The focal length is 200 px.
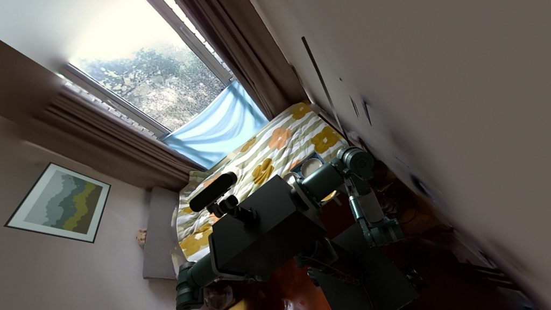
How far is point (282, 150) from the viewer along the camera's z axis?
2169 millimetres

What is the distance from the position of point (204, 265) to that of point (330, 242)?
0.71m

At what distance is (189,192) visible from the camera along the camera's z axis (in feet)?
8.40

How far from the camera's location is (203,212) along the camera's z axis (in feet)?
7.28

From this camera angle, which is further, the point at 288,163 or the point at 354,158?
the point at 288,163

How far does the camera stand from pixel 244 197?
2118mm

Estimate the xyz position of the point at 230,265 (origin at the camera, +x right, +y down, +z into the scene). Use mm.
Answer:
(-144, 352, 643)

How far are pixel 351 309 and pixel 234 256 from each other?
122.3 cm

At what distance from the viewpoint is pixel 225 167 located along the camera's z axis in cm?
249.3

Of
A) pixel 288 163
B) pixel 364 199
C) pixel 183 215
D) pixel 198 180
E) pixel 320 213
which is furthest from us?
pixel 198 180

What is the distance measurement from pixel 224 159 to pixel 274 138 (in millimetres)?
751

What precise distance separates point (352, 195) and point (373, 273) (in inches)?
32.88

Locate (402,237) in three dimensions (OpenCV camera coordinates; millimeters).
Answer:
(467, 301, 737)

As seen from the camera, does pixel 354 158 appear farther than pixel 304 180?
No

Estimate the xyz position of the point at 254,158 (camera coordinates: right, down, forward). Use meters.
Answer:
(-0.242, 0.041, 2.342)

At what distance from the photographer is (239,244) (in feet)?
2.08

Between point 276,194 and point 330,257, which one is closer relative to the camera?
point 276,194

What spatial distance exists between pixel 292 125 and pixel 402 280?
161.9 centimetres

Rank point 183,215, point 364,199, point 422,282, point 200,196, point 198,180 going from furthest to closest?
point 198,180 → point 183,215 → point 422,282 → point 364,199 → point 200,196

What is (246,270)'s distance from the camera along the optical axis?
707mm

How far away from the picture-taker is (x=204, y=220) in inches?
84.49

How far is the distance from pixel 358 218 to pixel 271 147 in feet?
5.00

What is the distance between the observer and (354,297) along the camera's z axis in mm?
1388
